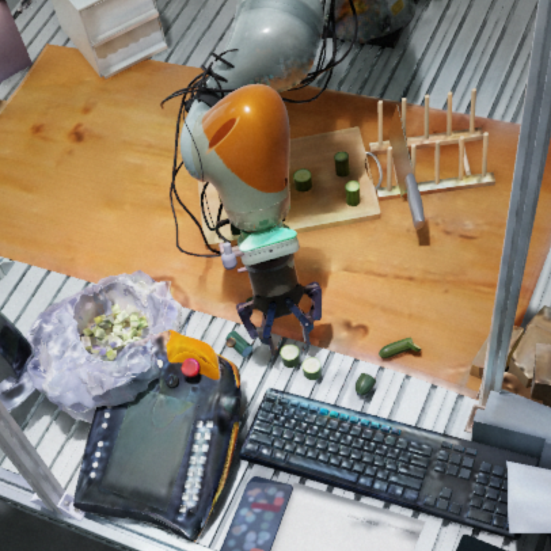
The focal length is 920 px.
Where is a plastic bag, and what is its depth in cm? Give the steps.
Pixel: (71, 341)
Opposite edges: (33, 383), (180, 305)
Span in the image = √((180 − 33)² + (383 − 305)²) = 166 px
Physical span ≈ 29.7 cm
Distance from the camera = focal length × physical span ÷ span in the image = 920 × 29.7 ÷ 166 = 164.6 cm
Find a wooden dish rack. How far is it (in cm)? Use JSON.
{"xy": [470, 182], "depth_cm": 168.9}
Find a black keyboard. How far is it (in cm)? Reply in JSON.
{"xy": [325, 448], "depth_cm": 144.7}
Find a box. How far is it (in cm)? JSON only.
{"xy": [122, 38], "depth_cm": 199.8}
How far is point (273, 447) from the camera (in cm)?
146.8
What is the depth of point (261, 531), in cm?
140.7
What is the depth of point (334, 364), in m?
1.55
